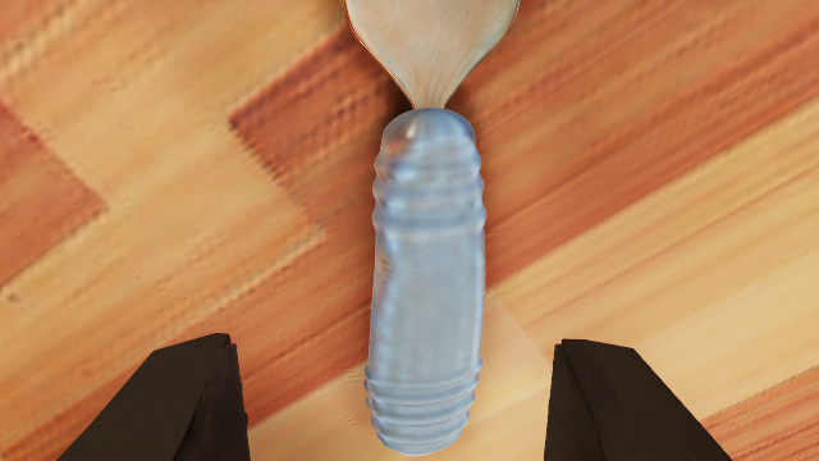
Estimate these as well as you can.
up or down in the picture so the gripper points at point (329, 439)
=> down
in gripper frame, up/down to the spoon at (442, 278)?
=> up: 6 millimetres
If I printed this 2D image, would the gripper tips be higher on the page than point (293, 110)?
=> no
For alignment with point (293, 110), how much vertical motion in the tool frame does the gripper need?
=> up: 31 millimetres
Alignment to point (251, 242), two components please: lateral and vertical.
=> left: 31 millimetres, then up: 4 millimetres
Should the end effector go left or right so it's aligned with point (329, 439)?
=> left
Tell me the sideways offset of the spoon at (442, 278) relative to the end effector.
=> right: 7 millimetres
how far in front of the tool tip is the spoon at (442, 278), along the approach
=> 26 millimetres
